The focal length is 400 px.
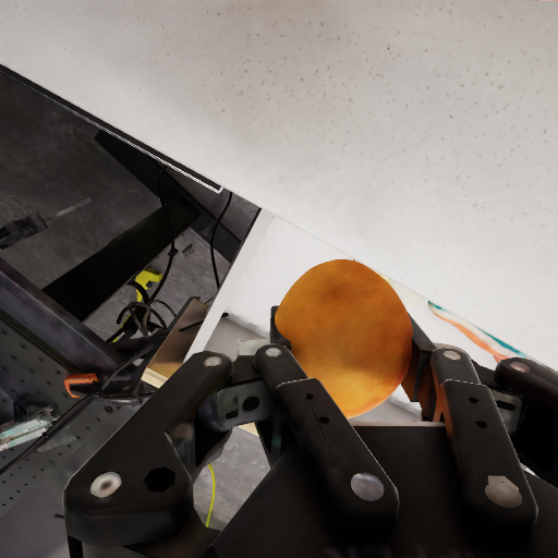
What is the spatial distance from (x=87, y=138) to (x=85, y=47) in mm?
1042

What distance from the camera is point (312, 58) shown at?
235mm

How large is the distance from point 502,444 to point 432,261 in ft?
0.682

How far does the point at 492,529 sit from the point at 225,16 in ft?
0.861

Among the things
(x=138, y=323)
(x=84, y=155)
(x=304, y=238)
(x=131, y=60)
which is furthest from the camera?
(x=84, y=155)

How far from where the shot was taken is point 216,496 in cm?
176.6

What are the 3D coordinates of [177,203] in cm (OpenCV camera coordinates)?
(-26.8, -19.9, 105.3)

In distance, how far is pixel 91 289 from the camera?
64.0cm

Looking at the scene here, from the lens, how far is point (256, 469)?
1659 millimetres

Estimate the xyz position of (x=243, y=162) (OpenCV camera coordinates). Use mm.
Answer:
(-23, -77, 266)

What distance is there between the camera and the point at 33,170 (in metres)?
1.222

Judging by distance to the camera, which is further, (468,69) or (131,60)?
(131,60)

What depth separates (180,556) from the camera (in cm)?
7.2

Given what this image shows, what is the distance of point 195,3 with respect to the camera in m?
0.231

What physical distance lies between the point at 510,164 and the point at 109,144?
3.484 ft

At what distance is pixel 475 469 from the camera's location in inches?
3.06

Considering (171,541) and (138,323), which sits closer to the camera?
(171,541)
